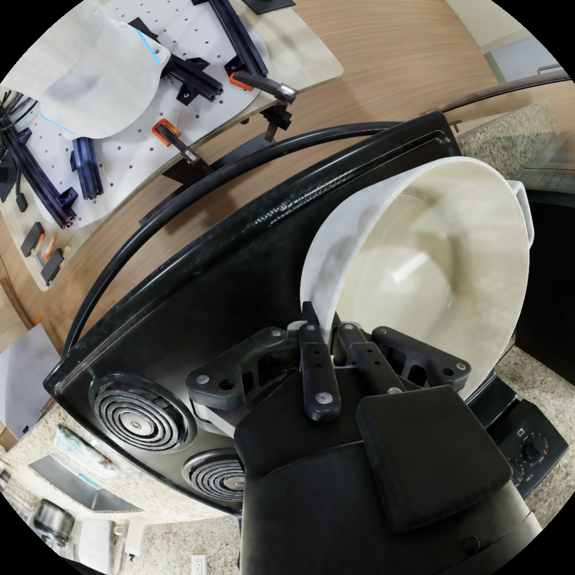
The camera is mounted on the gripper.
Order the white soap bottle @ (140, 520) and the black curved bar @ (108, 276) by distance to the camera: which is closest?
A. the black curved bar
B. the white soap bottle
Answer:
A
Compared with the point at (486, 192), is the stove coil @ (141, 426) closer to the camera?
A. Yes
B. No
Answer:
B
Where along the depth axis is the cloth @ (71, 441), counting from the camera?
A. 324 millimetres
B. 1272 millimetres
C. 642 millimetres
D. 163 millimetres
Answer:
A
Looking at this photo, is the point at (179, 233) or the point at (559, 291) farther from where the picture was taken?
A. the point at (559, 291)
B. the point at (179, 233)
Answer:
B
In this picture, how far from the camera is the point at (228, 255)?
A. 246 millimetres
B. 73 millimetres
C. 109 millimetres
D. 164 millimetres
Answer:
A
